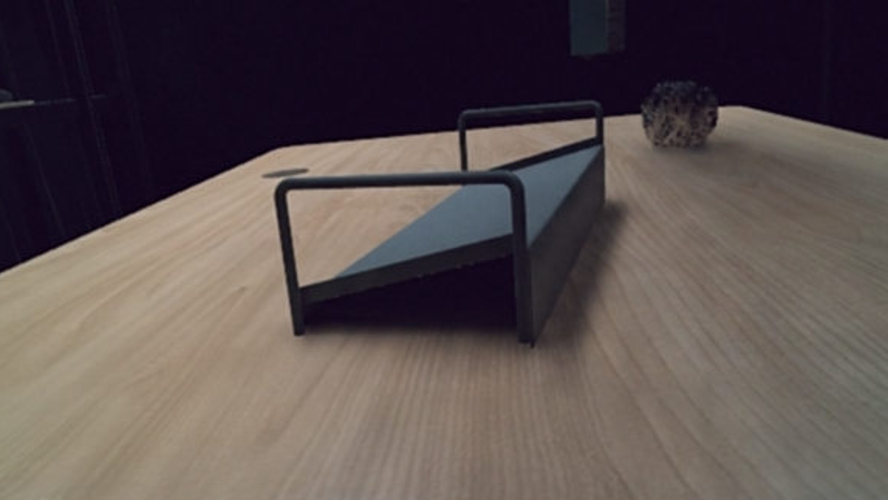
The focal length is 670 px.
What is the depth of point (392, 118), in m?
1.836
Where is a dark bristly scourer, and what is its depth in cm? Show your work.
Position in the image: (666, 126)
Opposite edges: (677, 80), (683, 146)
Size in pixels = √((683 − 677)² + (146 − 80)²) = 66 px
True size ≈ 5.7 cm
Depth = focal length × true size ÷ size in pixels = 670 × 5.7 ÷ 66 = 57.9 cm
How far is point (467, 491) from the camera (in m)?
0.157
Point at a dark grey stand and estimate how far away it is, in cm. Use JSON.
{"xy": [488, 217], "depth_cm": 29.7}
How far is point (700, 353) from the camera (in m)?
0.211
